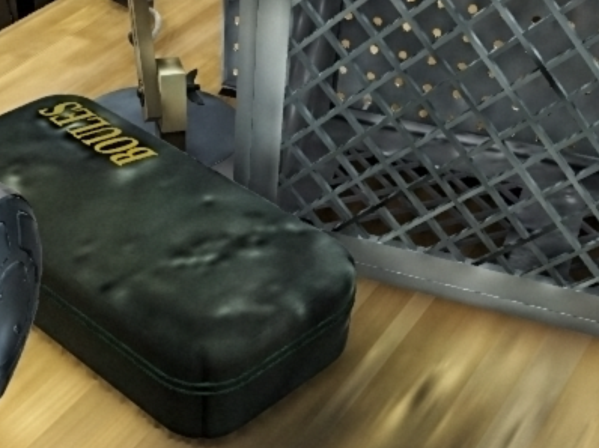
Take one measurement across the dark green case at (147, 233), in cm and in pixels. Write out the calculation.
Real span ≈ 16.5 cm
Edges: (60, 345), (203, 163)
Span in pixels = sqrt((203 - 60)^2 + (345 - 163)^2) = 231 px
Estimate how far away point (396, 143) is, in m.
0.875
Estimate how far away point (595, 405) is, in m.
0.675
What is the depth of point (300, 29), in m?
0.759
